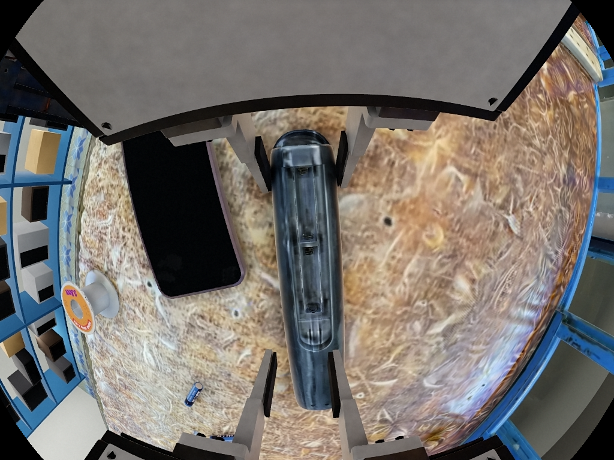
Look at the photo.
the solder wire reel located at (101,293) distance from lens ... 16.6 cm
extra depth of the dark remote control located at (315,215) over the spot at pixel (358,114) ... 6.0 cm
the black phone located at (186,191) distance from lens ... 15.3 cm
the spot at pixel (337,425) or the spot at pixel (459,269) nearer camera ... the spot at pixel (459,269)
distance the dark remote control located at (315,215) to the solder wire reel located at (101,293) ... 21.5 cm
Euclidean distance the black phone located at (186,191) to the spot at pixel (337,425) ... 28.1 cm
